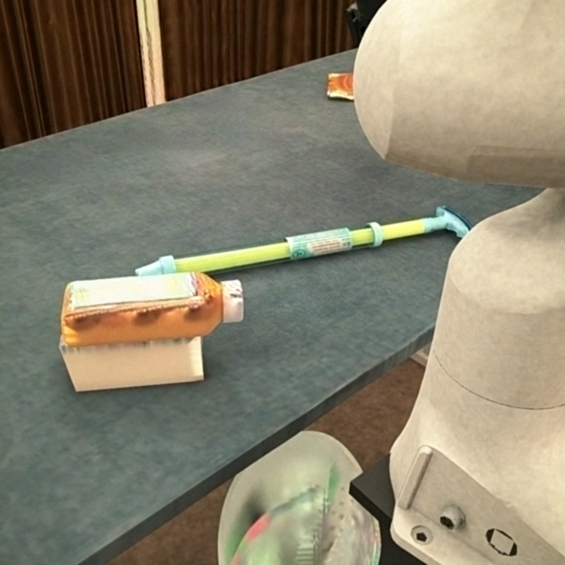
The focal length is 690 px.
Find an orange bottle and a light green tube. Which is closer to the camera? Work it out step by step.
Orange bottle: at (161, 316), depth: about 60.8 cm
Light green tube: at (459, 223), depth: about 88.4 cm
Comparison: 60.8 < 88.4
Closer to the camera: orange bottle
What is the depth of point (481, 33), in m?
0.332
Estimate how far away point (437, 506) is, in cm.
51.5
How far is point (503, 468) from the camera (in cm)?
46.6
